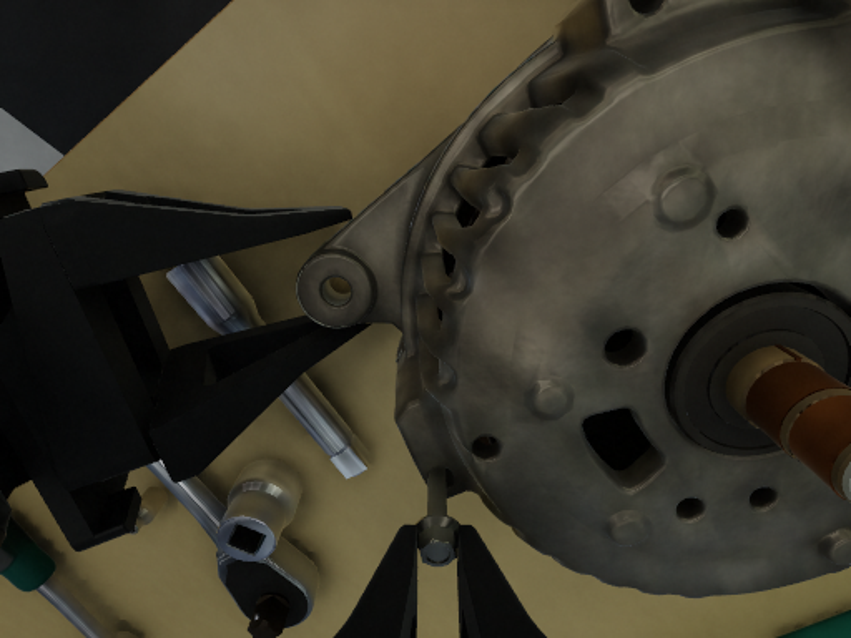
Tell the distance of the fingers tips to the silver socket at (246, 520). Answer in metres. Use a full sentence.
=> The silver socket at (246, 520) is located 0.146 m from the end effector's fingertips.
